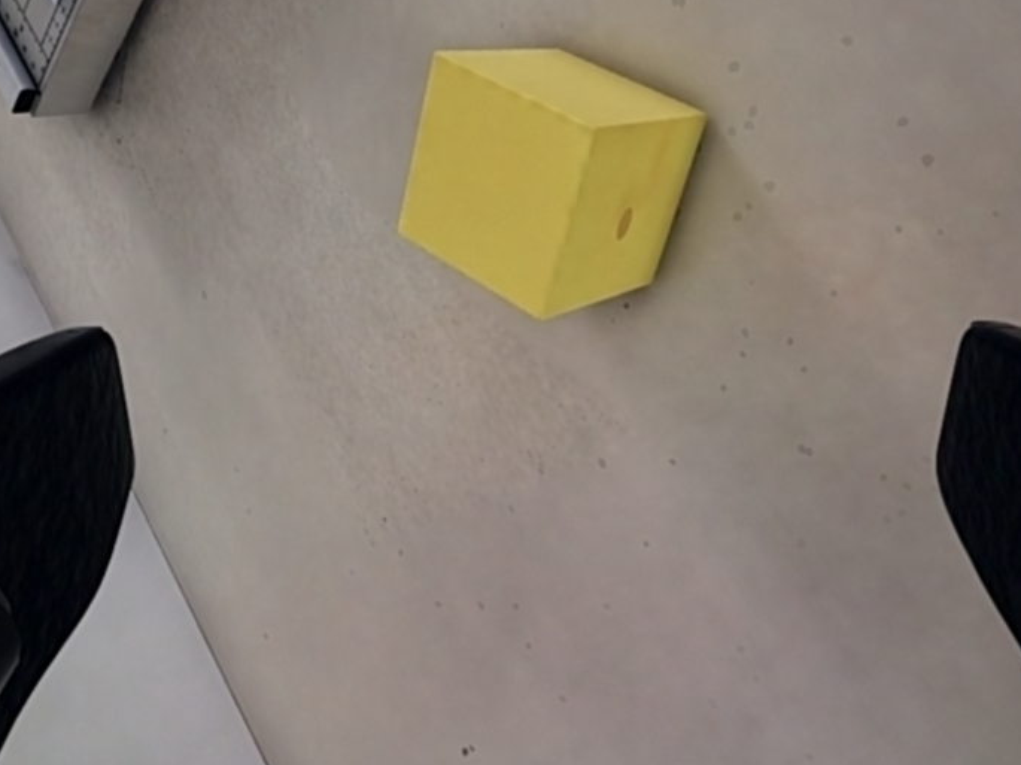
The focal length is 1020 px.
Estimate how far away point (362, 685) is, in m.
0.490
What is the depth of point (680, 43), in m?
0.313
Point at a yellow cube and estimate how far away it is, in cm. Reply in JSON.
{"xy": [523, 175], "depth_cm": 28.5}
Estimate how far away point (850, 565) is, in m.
0.314
